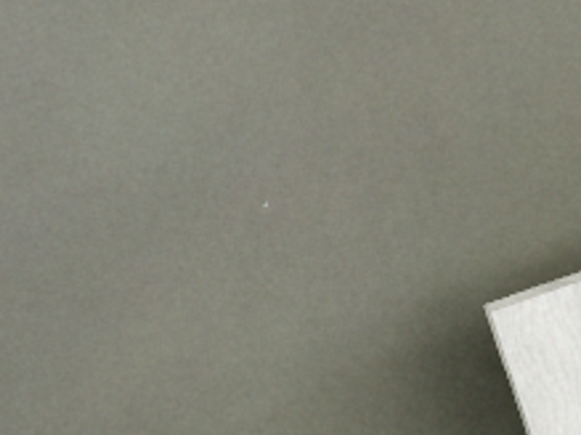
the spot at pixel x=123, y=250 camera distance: 59 centimetres.
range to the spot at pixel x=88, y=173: 58 centimetres.
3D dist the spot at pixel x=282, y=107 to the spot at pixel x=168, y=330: 16 centimetres.
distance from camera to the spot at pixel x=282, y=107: 57 centimetres.
